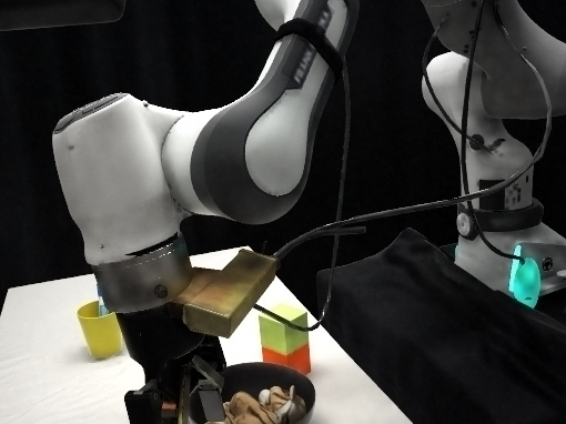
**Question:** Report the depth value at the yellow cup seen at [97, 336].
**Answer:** 0.985 m.

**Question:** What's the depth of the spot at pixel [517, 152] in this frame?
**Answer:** 0.945 m.

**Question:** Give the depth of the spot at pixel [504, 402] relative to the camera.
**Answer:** 0.741 m.

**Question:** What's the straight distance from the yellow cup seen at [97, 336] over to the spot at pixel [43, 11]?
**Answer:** 0.748 m.

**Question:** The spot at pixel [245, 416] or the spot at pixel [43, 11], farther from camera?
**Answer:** The spot at pixel [245, 416].

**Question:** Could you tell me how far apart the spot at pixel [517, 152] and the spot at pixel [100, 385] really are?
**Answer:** 0.755 m.

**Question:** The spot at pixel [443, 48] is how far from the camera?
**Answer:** 1.811 m.

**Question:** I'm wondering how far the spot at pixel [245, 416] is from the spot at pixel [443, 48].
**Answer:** 1.420 m.

